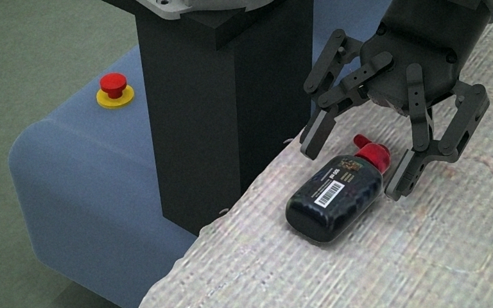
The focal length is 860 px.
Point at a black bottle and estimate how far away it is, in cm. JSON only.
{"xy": [325, 219], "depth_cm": 63.9}
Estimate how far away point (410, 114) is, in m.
0.65
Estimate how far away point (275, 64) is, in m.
0.94
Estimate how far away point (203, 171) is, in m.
1.02
